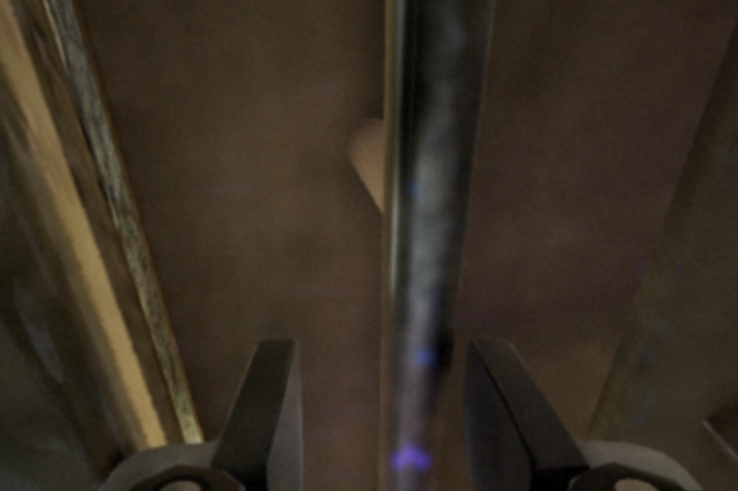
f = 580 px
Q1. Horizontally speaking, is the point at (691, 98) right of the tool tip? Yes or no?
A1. Yes

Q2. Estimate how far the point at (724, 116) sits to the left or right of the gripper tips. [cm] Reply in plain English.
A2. I need to move sideways to line up with the point at (724, 116), and the move is 7.5 cm right.

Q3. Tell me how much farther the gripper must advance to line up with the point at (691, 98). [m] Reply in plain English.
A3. Projected onto the approach axis, the distance from the fingertips to the point at (691, 98) comes to 0.033 m.

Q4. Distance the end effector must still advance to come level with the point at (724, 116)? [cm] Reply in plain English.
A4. The approach-axis offset between the TCP and the point at (724, 116) is 4.1 cm.

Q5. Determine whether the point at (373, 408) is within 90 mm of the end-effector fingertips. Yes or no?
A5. Yes

